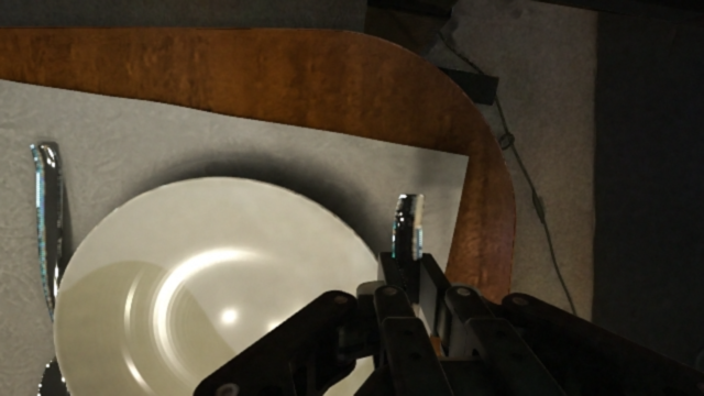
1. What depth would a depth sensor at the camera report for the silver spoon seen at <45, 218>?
22.0 centimeters
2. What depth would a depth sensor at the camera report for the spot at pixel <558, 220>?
106.9 centimeters
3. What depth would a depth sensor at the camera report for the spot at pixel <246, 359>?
8.6 centimeters
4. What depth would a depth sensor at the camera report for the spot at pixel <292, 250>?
22.5 centimeters
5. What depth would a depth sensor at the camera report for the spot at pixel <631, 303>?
112.5 centimeters
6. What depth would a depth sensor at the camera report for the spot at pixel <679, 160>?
103.3 centimeters
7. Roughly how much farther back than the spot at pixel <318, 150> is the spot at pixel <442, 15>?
9.6 centimeters
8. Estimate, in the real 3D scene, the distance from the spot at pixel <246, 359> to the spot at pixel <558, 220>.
119.6 centimeters
